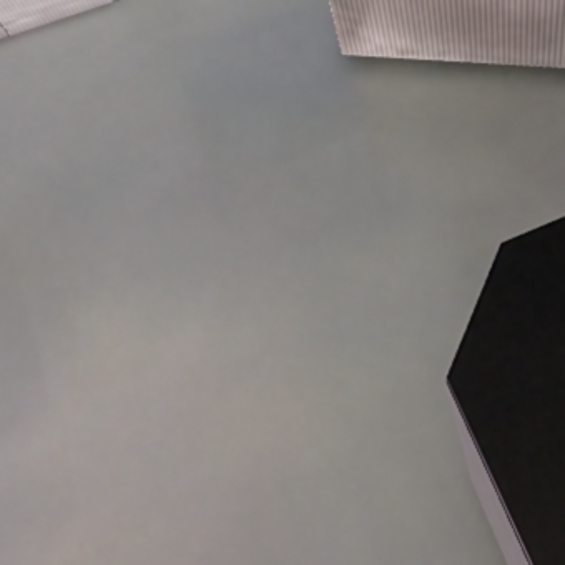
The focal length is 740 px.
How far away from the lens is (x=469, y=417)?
372mm

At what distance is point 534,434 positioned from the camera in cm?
35.9

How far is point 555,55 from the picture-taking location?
722 millimetres

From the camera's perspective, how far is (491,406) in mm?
371

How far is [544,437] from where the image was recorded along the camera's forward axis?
1.170 ft

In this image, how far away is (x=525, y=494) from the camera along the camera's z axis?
1.141 ft
